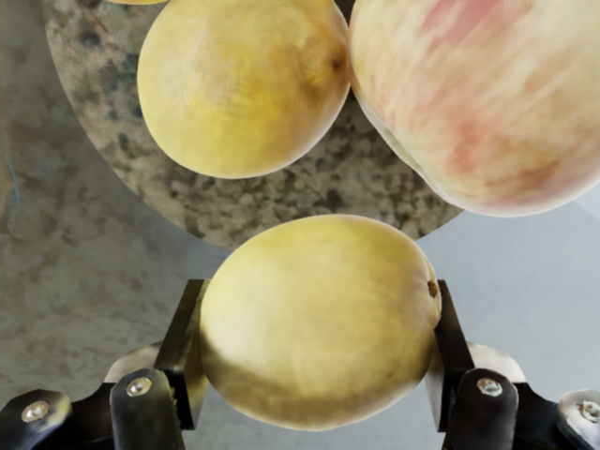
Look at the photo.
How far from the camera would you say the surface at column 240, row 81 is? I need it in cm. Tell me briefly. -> Maybe 12.0 cm.
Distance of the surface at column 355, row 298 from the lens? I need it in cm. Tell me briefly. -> Close to 10.7 cm.
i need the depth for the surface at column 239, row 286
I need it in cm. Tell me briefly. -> Maybe 11.5 cm.
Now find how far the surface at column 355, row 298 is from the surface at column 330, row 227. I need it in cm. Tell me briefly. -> Straight line: 2.1 cm.
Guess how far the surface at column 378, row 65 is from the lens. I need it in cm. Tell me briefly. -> I'd estimate 11.2 cm.
